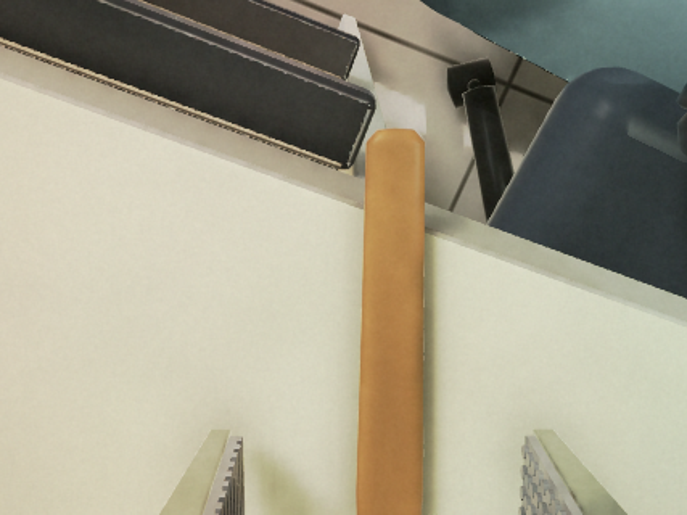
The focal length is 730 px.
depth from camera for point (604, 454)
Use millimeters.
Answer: 187 mm, roughly.
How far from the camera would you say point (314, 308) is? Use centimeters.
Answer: It's about 17.1 cm away.
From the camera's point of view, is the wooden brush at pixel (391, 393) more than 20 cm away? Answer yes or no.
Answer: No.
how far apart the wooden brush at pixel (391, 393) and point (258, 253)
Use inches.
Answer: It's about 1.8 in.
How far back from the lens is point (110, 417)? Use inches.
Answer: The depth is 7.2 in.
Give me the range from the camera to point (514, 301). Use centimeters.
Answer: Estimated at 17.1 cm.
